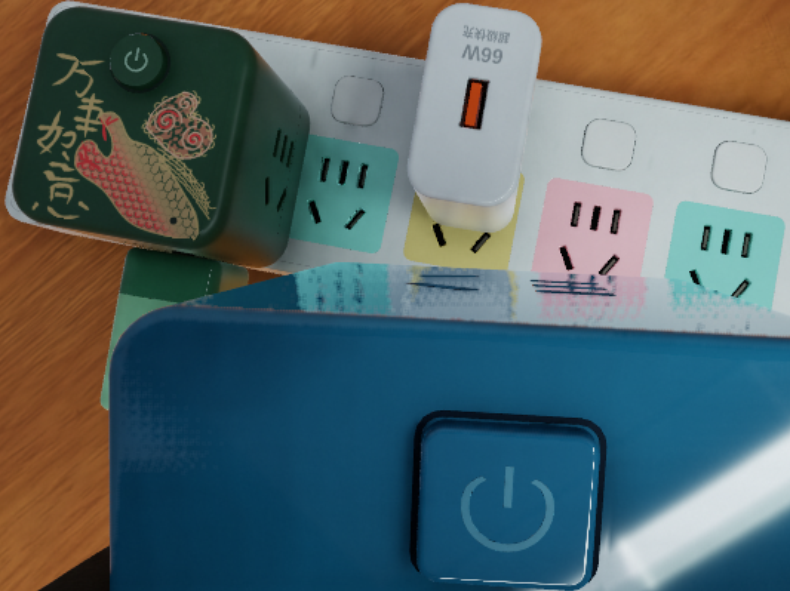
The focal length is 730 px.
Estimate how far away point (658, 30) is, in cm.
26.7
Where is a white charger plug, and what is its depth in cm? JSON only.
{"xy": [443, 172], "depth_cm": 18.6}
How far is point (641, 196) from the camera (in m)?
0.234
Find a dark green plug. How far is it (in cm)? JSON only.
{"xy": [143, 160], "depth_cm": 18.4}
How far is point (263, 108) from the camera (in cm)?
19.6
